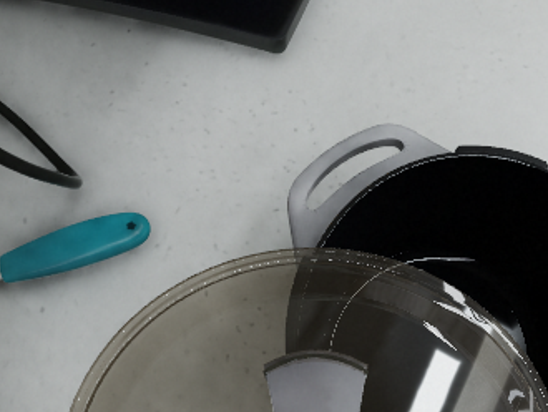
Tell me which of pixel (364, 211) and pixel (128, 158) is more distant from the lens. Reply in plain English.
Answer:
Probably pixel (128, 158).
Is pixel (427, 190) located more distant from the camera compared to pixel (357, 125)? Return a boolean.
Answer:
False
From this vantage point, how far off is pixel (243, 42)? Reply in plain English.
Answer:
It's 272 millimetres away.
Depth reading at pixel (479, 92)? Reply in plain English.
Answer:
Depth: 261 millimetres.
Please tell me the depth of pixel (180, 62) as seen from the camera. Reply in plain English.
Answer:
Around 275 millimetres.
